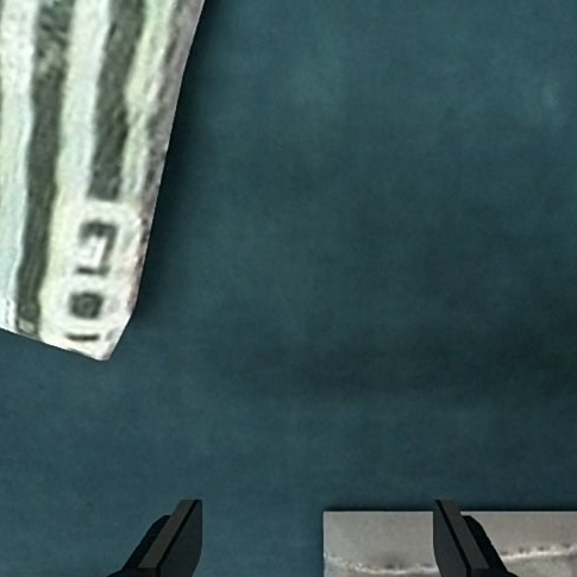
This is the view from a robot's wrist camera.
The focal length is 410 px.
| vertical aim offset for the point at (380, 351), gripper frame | 5 cm up |
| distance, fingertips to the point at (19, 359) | 18 cm |
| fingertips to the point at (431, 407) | 10 cm |
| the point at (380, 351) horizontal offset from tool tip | 3 cm right |
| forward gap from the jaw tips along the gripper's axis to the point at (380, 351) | 7 cm |
